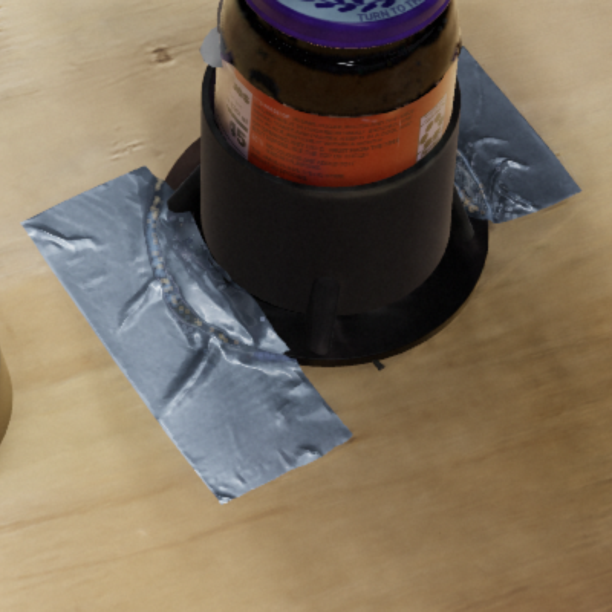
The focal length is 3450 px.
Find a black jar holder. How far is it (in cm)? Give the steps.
Position in the image: (390, 239)
Endpoints: (172, 212), (487, 225)
Apparent size = √((487 - 172)² + (225 - 212)²) = 315 px
Actual size ≈ 10.1 cm
Depth = focal length · actual size / apparent size = 3450 · 10.1 / 315 = 110.6 cm
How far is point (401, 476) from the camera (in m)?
1.046
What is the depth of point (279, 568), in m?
1.025
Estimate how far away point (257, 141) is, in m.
1.024
